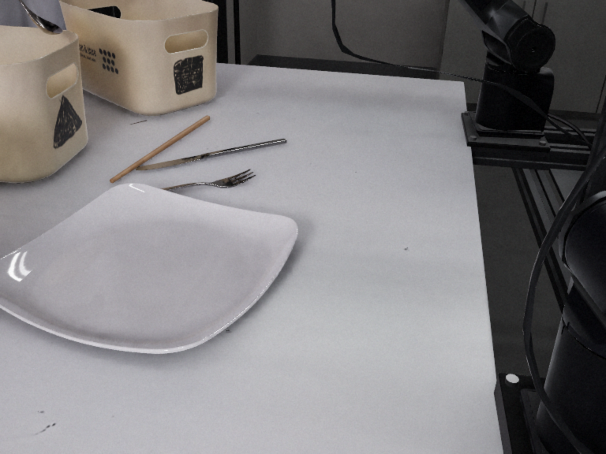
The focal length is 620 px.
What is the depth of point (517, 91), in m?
0.79
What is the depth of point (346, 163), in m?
0.80
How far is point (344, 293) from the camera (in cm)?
55.5
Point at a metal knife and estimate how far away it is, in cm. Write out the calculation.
Pixel: (277, 143)
Edges: (137, 170), (286, 140)
Size in the image = √((286 - 137)² + (170 - 140)²) = 152 px
Actual size ≈ 20.7 cm
Distance from the camera = focal length × actual size / size in the image = 620 × 20.7 / 152 = 84.4 cm
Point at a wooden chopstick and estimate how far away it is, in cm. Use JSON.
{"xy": [155, 151], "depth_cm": 80.5}
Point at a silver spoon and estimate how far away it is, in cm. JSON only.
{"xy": [50, 30], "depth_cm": 74.3}
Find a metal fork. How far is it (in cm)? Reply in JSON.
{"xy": [222, 183], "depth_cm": 73.9}
